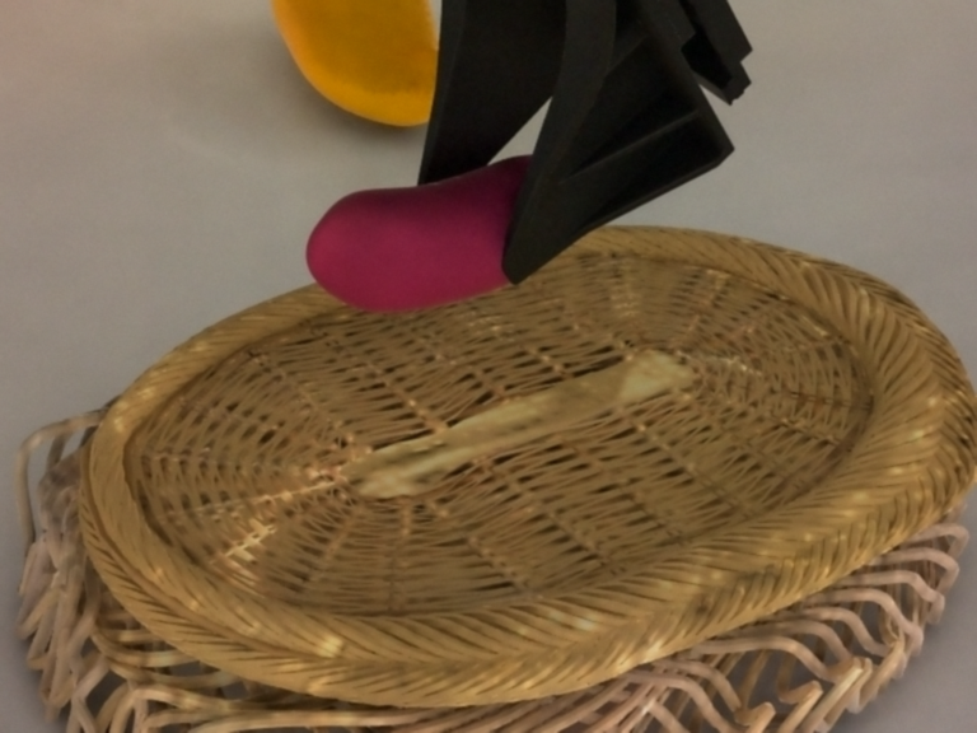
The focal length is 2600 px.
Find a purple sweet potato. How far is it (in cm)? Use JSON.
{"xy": [358, 258], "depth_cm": 79.0}
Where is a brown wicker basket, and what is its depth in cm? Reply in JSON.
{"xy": [683, 446], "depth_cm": 79.8}
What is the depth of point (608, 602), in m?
0.72
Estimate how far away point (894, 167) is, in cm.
109.5
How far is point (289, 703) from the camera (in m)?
0.71
